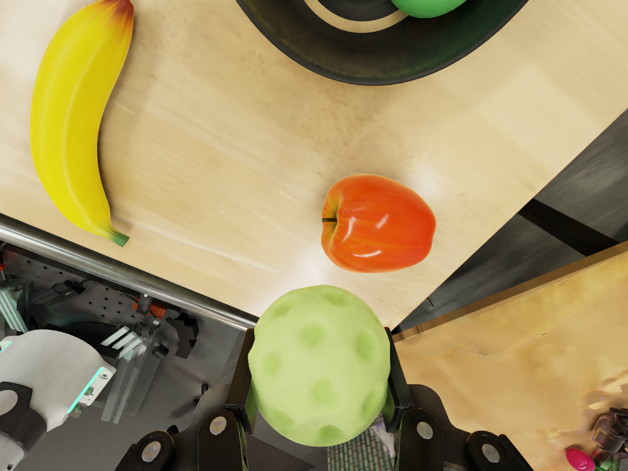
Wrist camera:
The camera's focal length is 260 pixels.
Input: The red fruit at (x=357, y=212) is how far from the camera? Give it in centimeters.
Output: 17.0
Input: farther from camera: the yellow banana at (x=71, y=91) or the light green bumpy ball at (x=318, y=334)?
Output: yellow banana
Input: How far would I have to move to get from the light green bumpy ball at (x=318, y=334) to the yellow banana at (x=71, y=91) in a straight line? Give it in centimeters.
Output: 21.6
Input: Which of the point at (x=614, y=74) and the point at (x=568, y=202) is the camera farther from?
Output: point at (x=568, y=202)
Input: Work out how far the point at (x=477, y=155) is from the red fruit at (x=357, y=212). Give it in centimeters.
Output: 12.8
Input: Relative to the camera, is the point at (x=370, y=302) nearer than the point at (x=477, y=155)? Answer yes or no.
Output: no
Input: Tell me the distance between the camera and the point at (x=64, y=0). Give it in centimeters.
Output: 17.2
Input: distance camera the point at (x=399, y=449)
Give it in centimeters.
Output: 8.3
